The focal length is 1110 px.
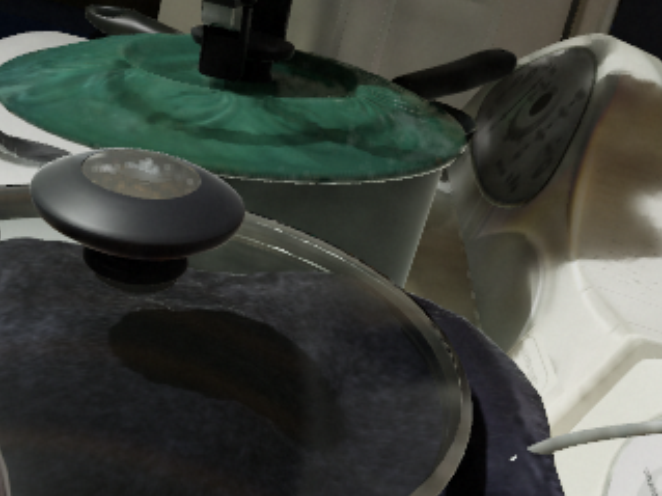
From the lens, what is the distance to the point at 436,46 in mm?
2202

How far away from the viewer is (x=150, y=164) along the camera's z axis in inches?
11.32

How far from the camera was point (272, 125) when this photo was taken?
0.50 metres

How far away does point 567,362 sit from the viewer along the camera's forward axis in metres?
0.54

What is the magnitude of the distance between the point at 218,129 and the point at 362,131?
0.227 feet

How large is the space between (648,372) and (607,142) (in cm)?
32.9

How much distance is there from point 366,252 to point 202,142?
0.13m

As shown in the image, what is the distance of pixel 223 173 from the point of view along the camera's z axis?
1.563 ft

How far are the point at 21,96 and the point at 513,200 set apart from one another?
375 millimetres

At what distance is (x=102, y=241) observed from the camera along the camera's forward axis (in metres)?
0.27

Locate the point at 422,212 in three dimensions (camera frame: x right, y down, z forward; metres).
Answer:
(0.050, -0.019, 0.609)

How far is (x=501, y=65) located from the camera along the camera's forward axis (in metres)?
0.79

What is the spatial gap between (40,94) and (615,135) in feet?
1.31

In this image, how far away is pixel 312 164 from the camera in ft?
1.60

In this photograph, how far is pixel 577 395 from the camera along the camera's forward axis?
51.1 cm

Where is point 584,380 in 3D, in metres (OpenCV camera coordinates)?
(0.118, 0.062, 0.511)

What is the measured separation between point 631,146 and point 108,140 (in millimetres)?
399

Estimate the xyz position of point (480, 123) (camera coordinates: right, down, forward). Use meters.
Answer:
(0.138, -0.115, 1.018)
